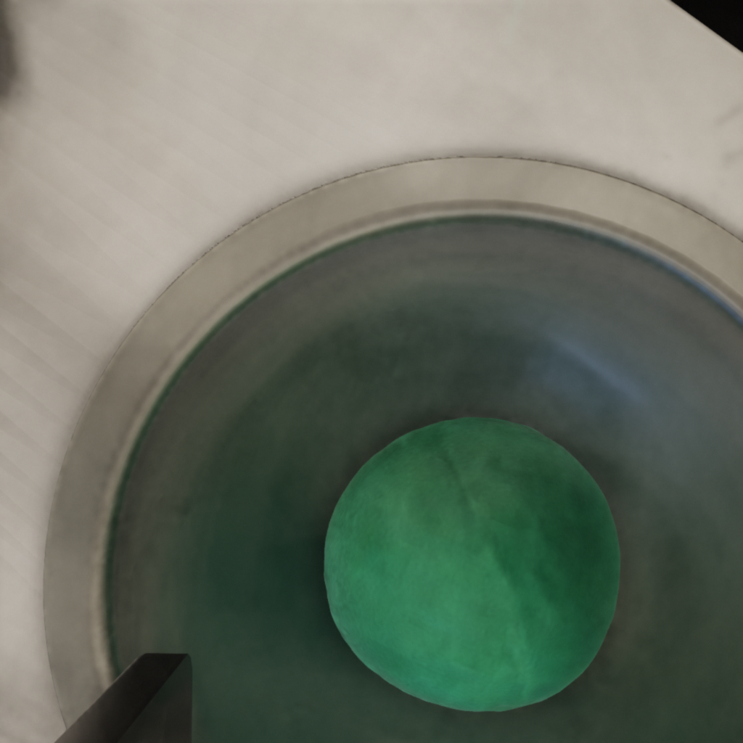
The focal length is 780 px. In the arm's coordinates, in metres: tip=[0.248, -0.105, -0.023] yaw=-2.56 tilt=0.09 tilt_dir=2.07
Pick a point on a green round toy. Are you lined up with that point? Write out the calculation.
Green round toy: pixel (423, 547)
Spot straight below the gripper: (446, 634)
Gap right in the image ≈ -0.004 m
Gap up in the image ≈ 0.014 m
Image right, in the arm's axes = (cos(yaw), sin(yaw)) = (cos(-2.56), sin(-2.56)) = (-0.836, -0.549)
Image up, in the arm's axes = (-sin(yaw), cos(yaw)) = (0.549, -0.836)
Move = gap right * image right + gap up * image up = -0.004 * (-0.836, -0.549) + 0.014 * (0.549, -0.836) = (0.011, -0.010) m
New position = tip + move = (0.248, -0.105) + (0.011, -0.010) = (0.259, -0.115) m
Distance to move = sqrt(0.011^2 + (-0.010)^2) = 0.015 m
Lined up (within 0.02 m)? 0.015 < 0.02, so yes
